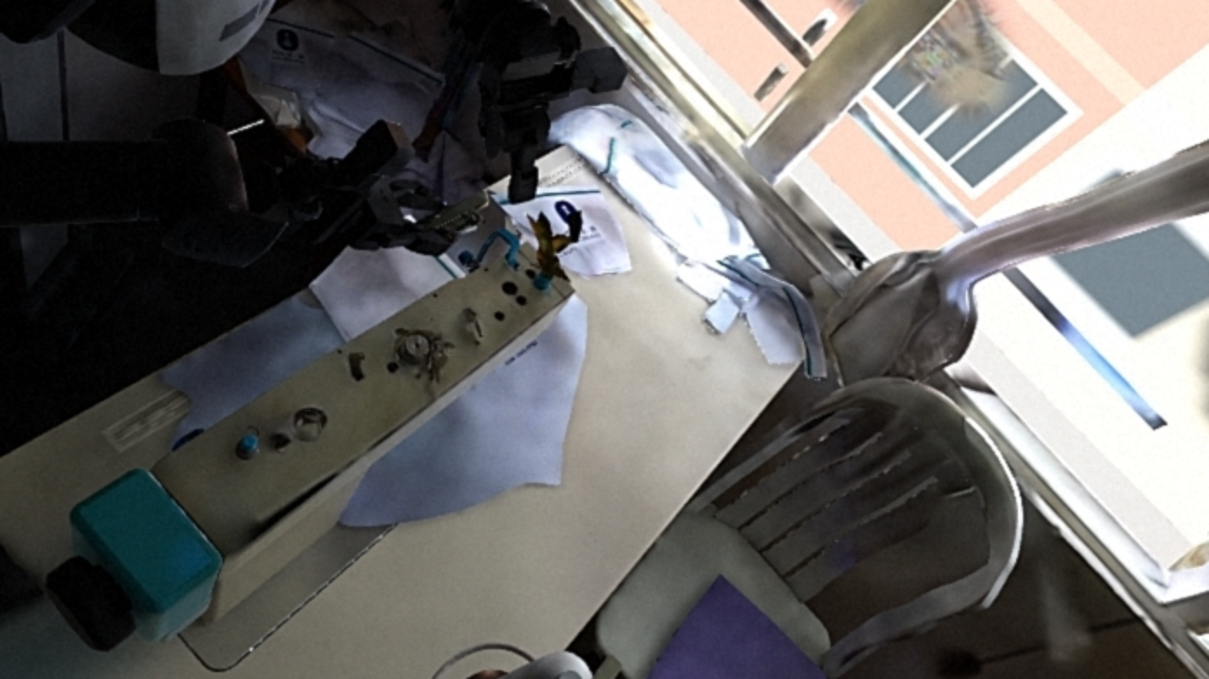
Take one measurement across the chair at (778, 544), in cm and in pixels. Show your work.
Physical size ≈ 44.4 cm
Edge pixels: (729, 458), (849, 670)
Size in pixels = √((849 − 729)² + (670 − 458)²) = 244 px
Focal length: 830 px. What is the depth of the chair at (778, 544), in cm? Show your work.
Depth = focal length × physical size / size in pixels = 830 × 44.4 / 244 = 151.0 cm
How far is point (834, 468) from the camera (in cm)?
149.2
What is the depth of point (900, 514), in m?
1.462
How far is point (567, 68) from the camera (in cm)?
94.9
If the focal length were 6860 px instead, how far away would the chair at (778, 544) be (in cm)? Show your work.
Depth = focal length × physical size / size in pixels = 6860 × 44.4 / 244 = 1248.3 cm
